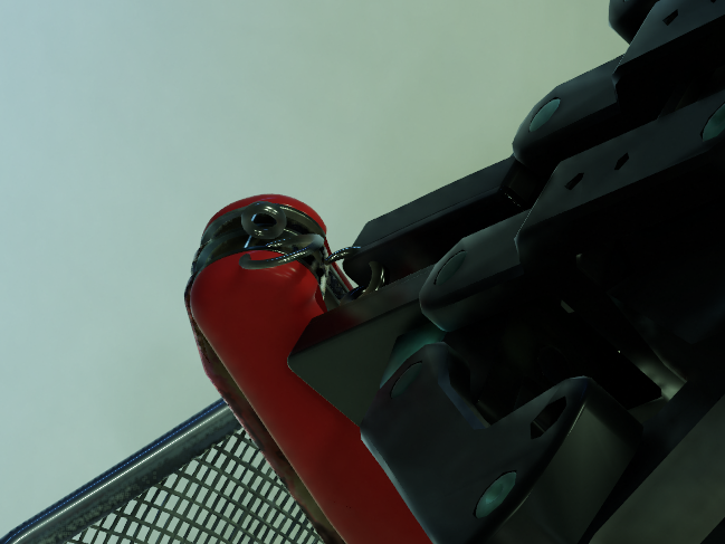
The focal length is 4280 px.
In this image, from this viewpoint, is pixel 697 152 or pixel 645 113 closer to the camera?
pixel 697 152

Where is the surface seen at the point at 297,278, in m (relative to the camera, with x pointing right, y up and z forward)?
(-0.008, -0.001, 0.517)

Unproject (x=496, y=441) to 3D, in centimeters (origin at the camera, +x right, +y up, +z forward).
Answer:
(1.4, -1.7, 43.3)

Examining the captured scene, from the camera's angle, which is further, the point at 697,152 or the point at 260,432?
the point at 260,432

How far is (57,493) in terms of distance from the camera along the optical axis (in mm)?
747

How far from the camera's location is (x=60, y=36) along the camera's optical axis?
0.800 metres

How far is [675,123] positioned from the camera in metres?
0.444

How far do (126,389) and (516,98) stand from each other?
97 millimetres

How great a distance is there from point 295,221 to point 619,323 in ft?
0.236

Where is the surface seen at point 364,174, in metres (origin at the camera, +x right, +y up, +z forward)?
(0.000, 0.018, 0.788)

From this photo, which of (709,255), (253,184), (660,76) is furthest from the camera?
(253,184)

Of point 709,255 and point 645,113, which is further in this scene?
point 645,113

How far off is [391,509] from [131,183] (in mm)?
249

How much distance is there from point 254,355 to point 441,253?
0.029 meters

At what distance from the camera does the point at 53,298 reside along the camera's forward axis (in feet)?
2.522

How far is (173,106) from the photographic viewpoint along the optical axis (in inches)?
31.23

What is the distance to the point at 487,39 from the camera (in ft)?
2.645

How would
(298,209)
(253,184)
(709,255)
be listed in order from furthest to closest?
(253,184) → (298,209) → (709,255)

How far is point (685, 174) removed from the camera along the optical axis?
0.434 m

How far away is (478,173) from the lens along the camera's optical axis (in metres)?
0.507

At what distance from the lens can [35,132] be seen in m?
0.788

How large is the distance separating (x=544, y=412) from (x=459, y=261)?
0.179ft

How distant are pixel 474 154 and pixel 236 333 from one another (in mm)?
272
